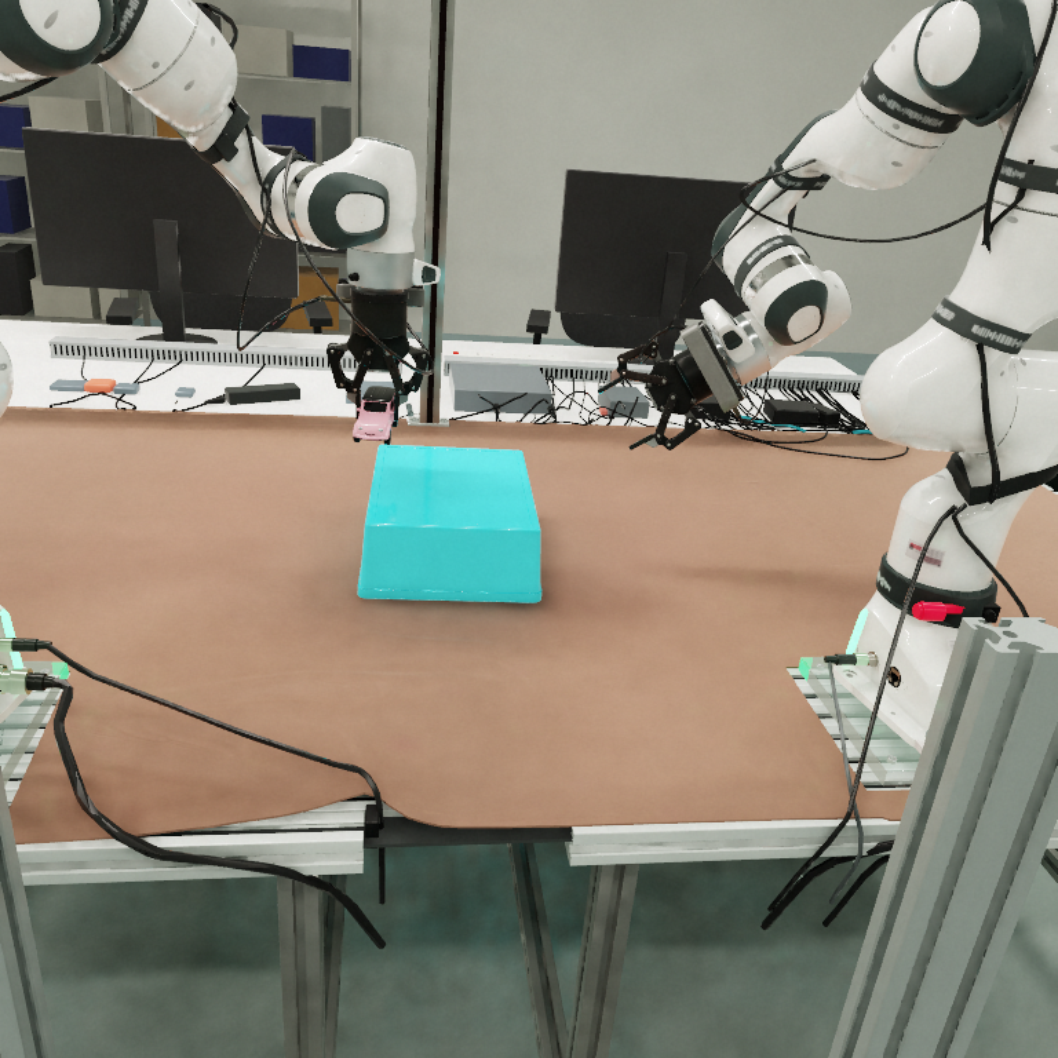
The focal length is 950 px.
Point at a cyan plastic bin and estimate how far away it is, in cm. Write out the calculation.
Location: (447, 502)
Edges: (365, 521), (539, 525)
Apparent size = √((539 − 365)² + (525 − 521)²) = 174 px
Physical size ≈ 22.7 cm
Distance from the camera = focal length × physical size / apparent size = 950 × 22.7 / 174 = 123.9 cm
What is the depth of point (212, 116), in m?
0.985
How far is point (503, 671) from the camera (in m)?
1.115
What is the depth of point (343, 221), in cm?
112.1
